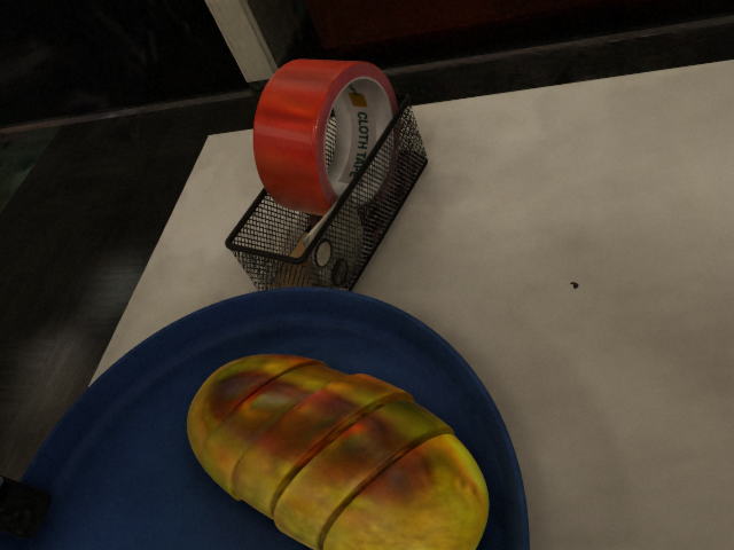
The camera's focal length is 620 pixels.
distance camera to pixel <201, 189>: 522mm
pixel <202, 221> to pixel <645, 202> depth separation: 115mm
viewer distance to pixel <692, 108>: 416mm
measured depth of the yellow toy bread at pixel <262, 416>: 275mm
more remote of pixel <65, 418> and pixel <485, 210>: pixel <485, 210>
